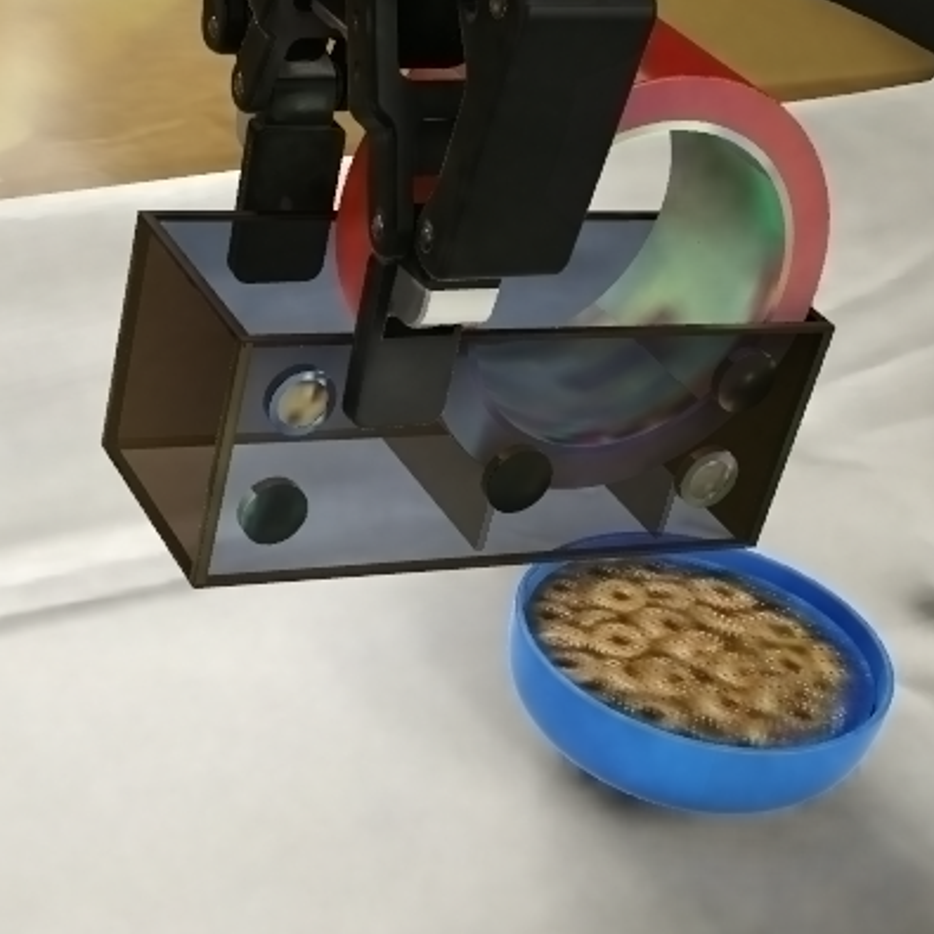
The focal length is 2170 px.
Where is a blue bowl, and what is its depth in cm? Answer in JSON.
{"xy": [623, 672], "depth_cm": 55.6}
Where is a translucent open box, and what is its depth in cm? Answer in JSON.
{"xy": [618, 455], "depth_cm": 48.0}
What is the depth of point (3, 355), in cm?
72.6
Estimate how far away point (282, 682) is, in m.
0.594
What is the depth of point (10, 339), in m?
0.736
